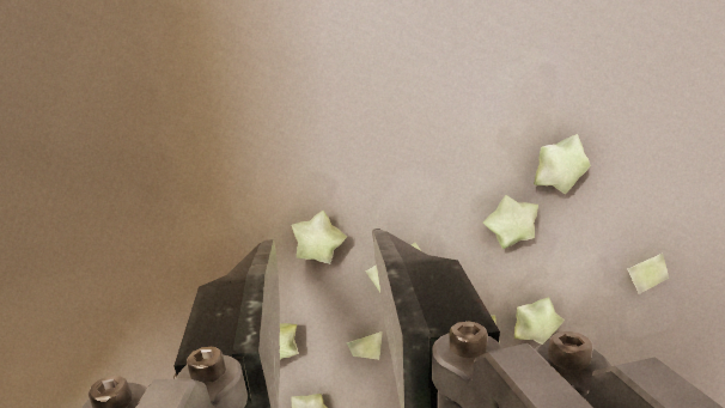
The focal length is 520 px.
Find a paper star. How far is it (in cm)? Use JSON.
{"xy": [317, 237], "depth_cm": 14.7}
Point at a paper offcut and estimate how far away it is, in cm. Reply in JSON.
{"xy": [355, 346], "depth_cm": 16.8}
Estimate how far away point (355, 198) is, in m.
0.152
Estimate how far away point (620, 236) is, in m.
0.158
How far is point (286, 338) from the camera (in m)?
0.160
